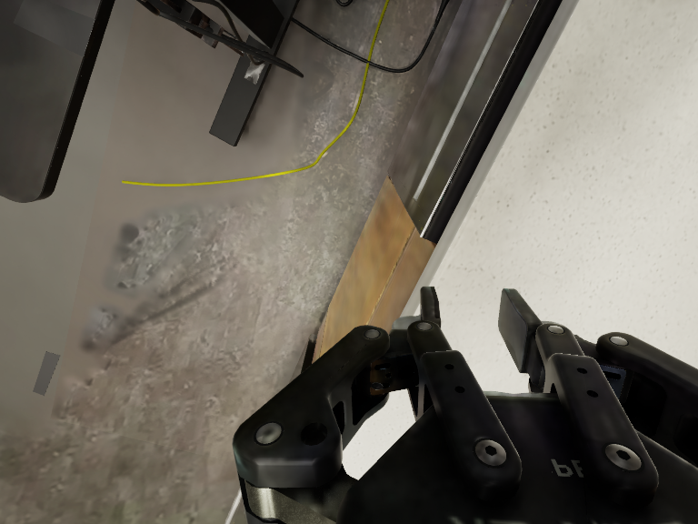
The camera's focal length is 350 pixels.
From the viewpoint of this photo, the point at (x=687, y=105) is 215 millimetres away.
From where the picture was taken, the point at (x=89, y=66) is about 303 millimetres away.
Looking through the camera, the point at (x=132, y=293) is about 1251 millimetres away.
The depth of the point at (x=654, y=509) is 57 millimetres.
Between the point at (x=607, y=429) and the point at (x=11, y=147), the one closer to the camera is the point at (x=607, y=429).
